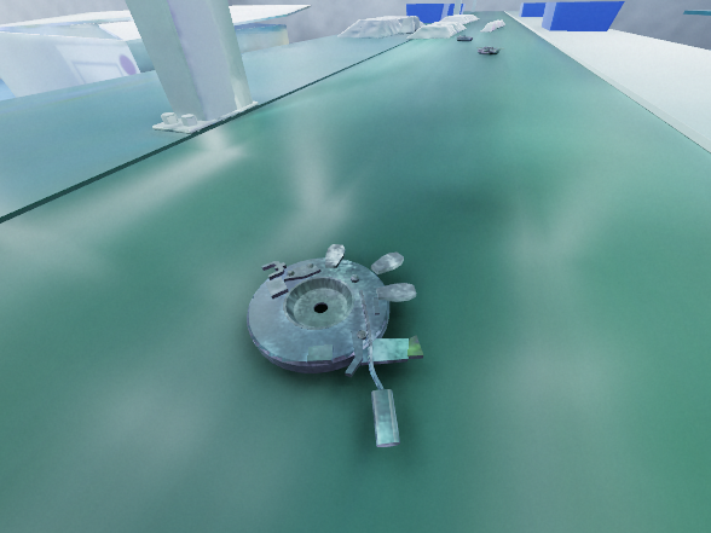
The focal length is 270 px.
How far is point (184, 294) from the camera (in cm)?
9.5
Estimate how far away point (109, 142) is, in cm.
19.8
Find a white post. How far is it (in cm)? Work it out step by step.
Location: (195, 6)
Edge pixels: (142, 41), (230, 16)
Apparent span = √((230 - 142)² + (41 - 16)²) = 91 px
Physical span ≈ 6.9 cm
Distance = focal length · physical span / apparent span = 270 · 6.9 / 91 = 20.5 cm
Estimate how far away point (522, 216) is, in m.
0.128
